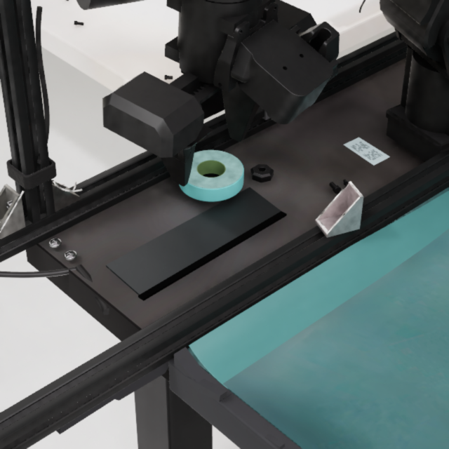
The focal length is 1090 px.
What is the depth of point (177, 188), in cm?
85.6
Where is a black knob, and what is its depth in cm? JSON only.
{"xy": [264, 172], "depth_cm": 86.0}
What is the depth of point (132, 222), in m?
0.822
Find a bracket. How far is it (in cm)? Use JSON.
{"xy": [346, 208], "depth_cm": 78.8}
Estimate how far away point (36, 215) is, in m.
0.784
